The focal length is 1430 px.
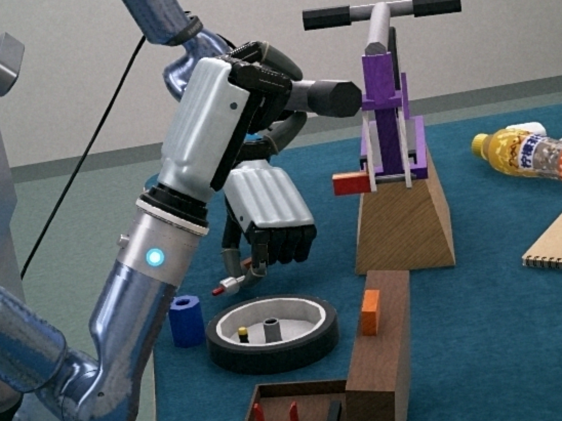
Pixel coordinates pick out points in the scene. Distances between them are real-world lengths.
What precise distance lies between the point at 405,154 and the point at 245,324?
25.8 cm

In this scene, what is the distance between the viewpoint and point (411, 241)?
1.636 meters

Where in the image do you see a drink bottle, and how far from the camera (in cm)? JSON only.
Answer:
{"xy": [507, 159], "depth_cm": 186.9}

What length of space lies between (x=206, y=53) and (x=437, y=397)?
0.599 meters

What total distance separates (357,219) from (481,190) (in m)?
0.173

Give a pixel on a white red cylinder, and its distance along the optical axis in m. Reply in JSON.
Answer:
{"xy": [230, 285], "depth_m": 1.615}

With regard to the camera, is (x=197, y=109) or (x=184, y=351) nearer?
(x=197, y=109)

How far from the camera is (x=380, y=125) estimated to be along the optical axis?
5.106 feet

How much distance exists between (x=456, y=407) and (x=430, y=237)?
33.4cm

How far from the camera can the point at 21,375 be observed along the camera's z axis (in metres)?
1.099

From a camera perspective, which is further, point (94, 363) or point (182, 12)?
point (182, 12)

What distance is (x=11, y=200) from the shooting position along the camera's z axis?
1516mm

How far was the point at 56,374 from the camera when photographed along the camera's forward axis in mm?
1131

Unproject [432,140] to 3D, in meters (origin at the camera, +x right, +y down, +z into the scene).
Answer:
(0.221, -0.102, 2.090)

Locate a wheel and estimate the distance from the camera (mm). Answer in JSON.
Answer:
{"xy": [244, 350], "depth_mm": 1448}

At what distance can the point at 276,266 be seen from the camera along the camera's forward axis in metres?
1.720

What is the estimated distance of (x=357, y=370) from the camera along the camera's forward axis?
1.149 meters

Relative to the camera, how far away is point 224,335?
1.525 meters

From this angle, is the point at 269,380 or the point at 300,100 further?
the point at 269,380

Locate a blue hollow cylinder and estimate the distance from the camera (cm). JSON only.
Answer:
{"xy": [183, 326], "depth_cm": 152.8}

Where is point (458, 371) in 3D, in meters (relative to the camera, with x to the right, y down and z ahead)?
(0.174, 0.158, 1.402)
